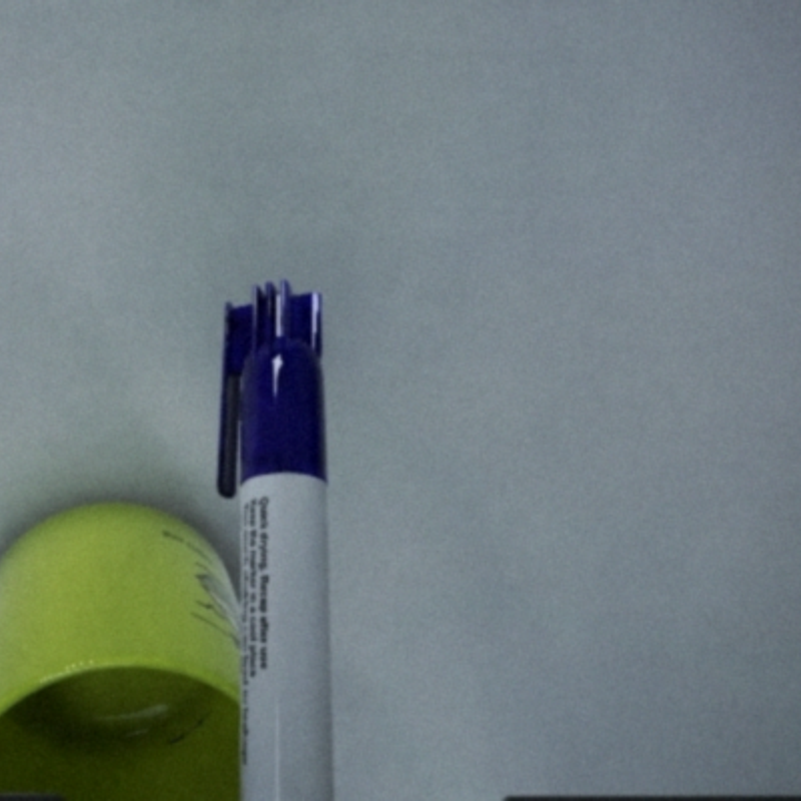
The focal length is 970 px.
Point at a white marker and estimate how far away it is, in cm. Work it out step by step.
Position in the image: (285, 565)
Edge pixels: (240, 636), (329, 636)
Size in the image = 329 − 240 = 89 px
Actual size ≈ 1.4 cm
Depth = focal length × actual size / size in the image = 970 × 1.4 / 89 = 15.3 cm
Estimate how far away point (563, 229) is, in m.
0.31
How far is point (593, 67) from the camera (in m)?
0.30
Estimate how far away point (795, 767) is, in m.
0.40
